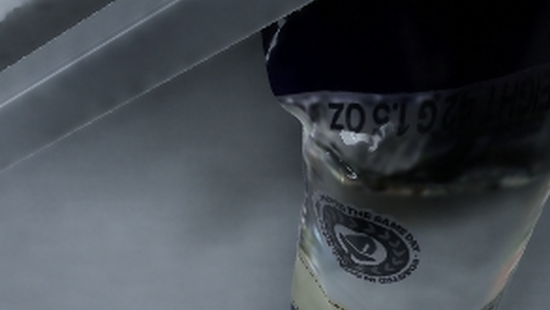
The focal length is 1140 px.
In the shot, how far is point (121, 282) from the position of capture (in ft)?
0.69

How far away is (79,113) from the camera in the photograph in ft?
0.44

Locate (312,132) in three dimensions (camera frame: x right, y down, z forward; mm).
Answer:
(5, -3, 154)

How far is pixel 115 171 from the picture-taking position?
0.582ft

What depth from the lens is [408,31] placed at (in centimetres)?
13.9

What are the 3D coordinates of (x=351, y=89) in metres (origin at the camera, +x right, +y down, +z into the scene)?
(0.010, -0.008, 0.147)

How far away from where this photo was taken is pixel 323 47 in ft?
0.47

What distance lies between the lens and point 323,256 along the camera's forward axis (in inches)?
7.00

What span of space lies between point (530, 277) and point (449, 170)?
0.07 meters

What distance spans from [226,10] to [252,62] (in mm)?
36

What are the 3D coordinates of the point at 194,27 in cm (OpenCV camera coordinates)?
(-0.9, -1.4, 12.2)

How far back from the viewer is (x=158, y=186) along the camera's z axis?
0.597 feet

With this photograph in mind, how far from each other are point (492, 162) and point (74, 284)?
0.09 meters

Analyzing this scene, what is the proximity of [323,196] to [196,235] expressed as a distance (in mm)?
40

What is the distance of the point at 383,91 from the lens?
14.5 centimetres

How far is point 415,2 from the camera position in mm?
137
